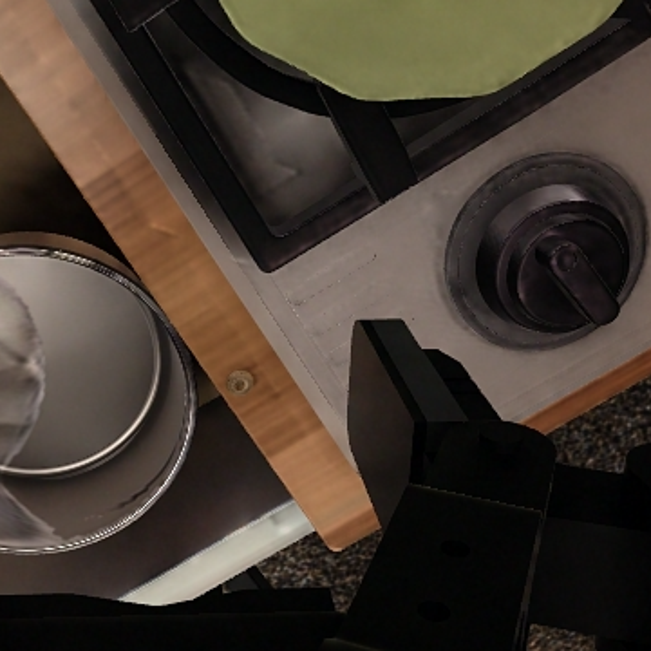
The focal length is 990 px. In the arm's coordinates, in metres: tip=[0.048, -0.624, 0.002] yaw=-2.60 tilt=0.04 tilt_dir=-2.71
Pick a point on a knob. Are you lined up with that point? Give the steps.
Knob: at (534, 241)
Spot straight below the gripper: (143, 217)
Error right in the image: about 0.087 m
Error up in the image: about 0.000 m
Image right, in the arm's axes = (cos(yaw), sin(yaw)) = (cos(-2.60), sin(-2.60)) = (-0.857, -0.516)
Image up, in the arm's axes = (-sin(yaw), cos(yaw)) = (0.516, -0.857)
Move = error right * image right + error up * image up = 0.087 * (-0.857, -0.516) + 0.000 * (0.516, -0.857) = (-0.075, -0.045) m
Target = tip + move = (0.048, -0.624) + (-0.075, -0.045) = (-0.027, -0.669) m
Distance to move = sqrt((-0.075)^2 + (-0.045)^2) = 0.087 m
Lined up (within 0.02 m)? 0.087 >= 0.02, so no
